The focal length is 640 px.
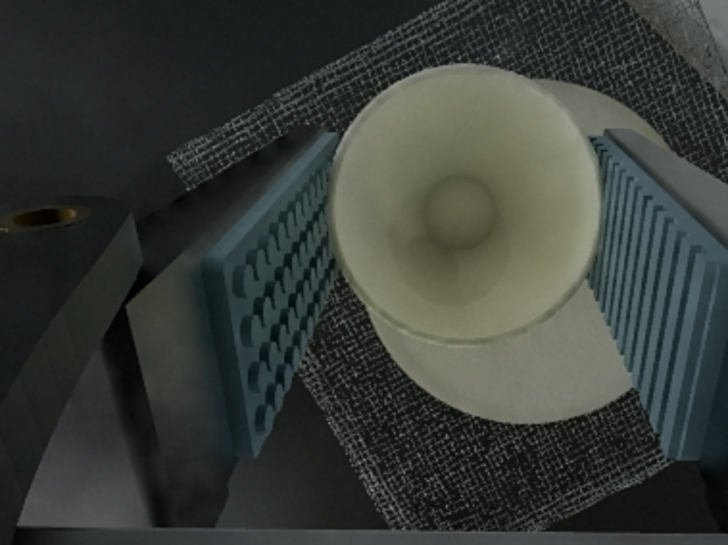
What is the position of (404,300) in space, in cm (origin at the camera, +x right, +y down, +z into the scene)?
(0.8, 0.5, 11.4)

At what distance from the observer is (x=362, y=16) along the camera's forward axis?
1.091ft

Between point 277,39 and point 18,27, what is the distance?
130mm

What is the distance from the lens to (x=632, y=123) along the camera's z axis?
0.18 m

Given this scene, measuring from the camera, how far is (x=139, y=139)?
355 mm

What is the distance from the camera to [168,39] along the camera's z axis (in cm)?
34.9

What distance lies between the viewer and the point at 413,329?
9.8 centimetres

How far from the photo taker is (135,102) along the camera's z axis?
1.162 feet

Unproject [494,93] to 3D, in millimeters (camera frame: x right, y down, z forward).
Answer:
(22, -29, 103)

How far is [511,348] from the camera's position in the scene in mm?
189

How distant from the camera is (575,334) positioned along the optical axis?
186 mm

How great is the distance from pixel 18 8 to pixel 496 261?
32.7cm

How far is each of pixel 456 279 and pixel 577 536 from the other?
0.11 metres

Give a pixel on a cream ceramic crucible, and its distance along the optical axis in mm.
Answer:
(438,189), 137 mm

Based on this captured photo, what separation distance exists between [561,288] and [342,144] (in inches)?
1.58
